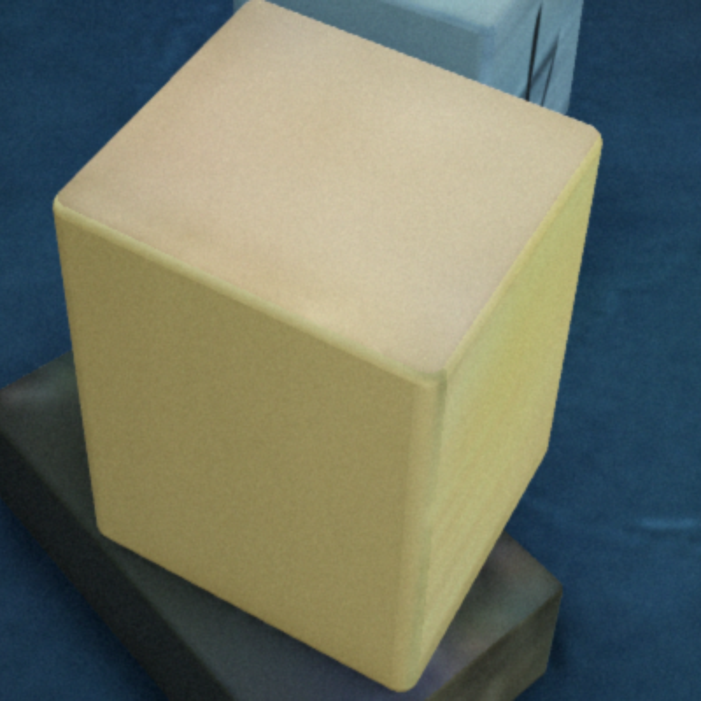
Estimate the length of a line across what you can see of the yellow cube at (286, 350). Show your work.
Actual size ~ 10.4 cm
Edge pixels: (169, 571), (438, 66)
Size in pixels = sqrt((438 - 169)**2 + (571 - 66)**2) = 572 px
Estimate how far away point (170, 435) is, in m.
0.26
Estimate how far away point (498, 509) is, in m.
0.29
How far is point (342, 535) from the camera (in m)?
0.25
